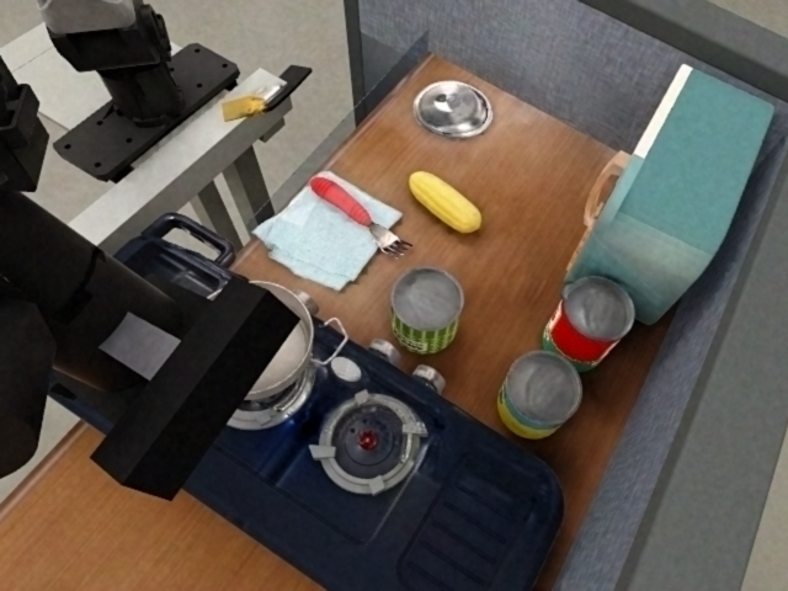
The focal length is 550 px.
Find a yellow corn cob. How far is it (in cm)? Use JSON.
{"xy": [446, 198], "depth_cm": 56.7}
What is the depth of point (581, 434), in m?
0.498
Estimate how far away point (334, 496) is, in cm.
41.0
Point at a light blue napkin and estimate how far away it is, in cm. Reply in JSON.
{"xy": [319, 232], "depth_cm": 55.9}
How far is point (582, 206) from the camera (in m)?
0.620
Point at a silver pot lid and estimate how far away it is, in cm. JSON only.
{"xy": [462, 116], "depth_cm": 65.0}
